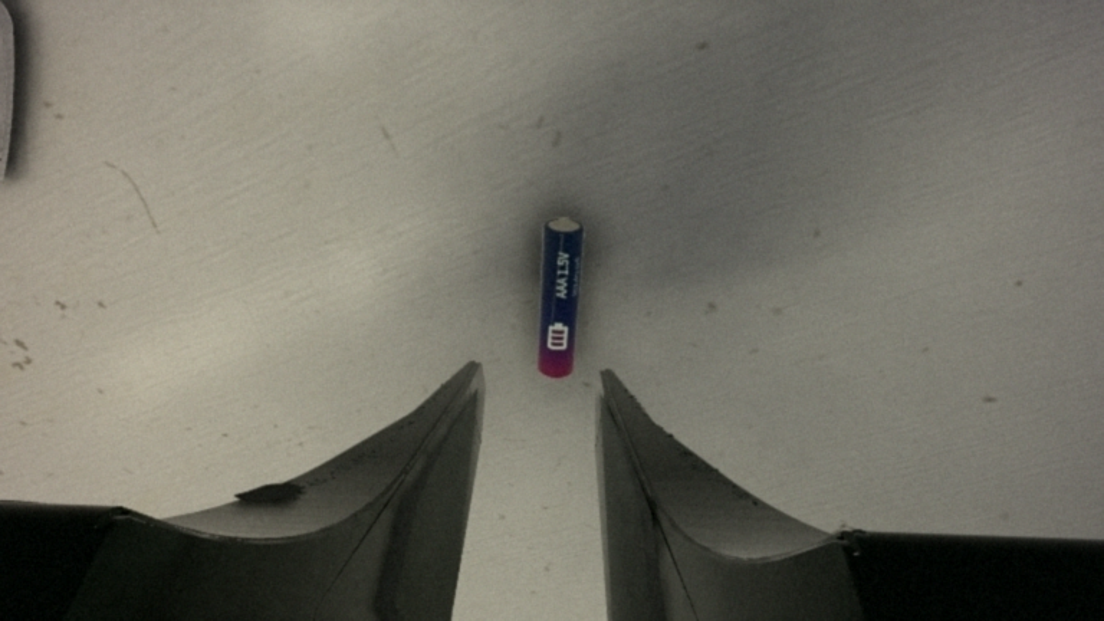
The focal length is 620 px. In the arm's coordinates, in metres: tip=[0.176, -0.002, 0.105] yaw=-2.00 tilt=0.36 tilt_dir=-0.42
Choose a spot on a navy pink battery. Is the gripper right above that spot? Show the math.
Navy pink battery: pixel (555, 299)
Going straight down, the gripper lands at: (541, 300)
Gap right in the image ≈ 0.004 m
Gap up in the image ≈ 0.002 m
Image right, in the arm's axes = (cos(yaw), sin(yaw)) = (cos(-2.00), sin(-2.00)) = (-0.416, -0.909)
Image up, in the arm's axes = (-sin(yaw), cos(yaw)) = (0.909, -0.416)
Move = gap right × image right + gap up × image up = 0.004 × (-0.416, -0.909) + 0.002 × (0.909, -0.416) = (0.000, -0.004) m
New position = tip + move = (0.176, -0.002) + (0.000, -0.004) = (0.176, -0.006) m
Length of the move = √(0.000² + (-0.004)²) = 0.004 m
Lined up (within 0.02 m)? 0.004 < 0.02, so yes
